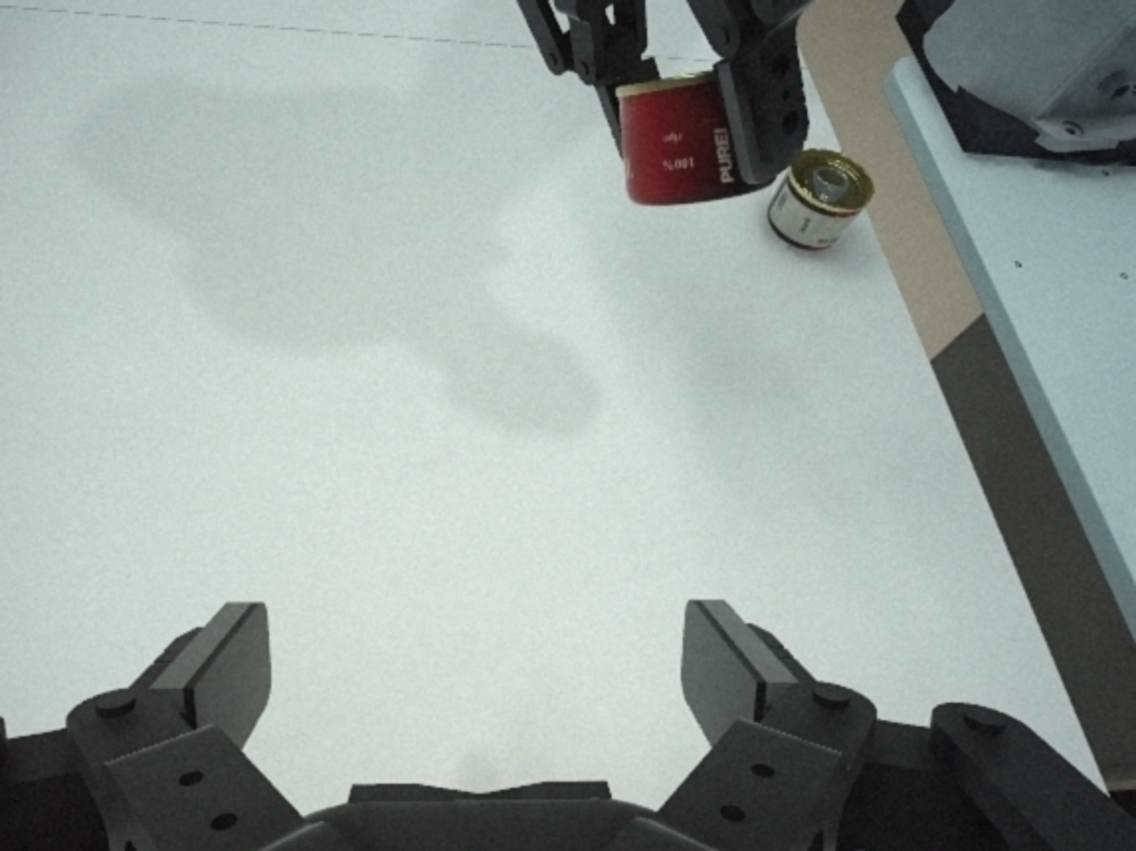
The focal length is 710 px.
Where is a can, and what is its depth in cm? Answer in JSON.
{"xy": [673, 109], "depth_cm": 21.7}
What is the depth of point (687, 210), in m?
0.455
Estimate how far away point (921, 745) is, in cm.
10.0
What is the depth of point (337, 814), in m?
0.079
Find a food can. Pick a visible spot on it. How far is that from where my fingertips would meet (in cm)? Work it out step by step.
Where the fingertips would meet: pixel (478, 632), depth: about 15.2 cm
Food can: pixel (804, 210), depth: about 42.6 cm
Ahead = object depth - fingertip depth = 42.6 - 15.2 = 27.4 cm
Right of the fingertips: about 18.7 cm
Down from the fingertips: about -19.3 cm
Straight-line distance = sqrt(ahead^2 + right^2 + down^2) = sqrt(27.4^2 + 18.7^2 + (-19.3)^2) = 38.4 cm
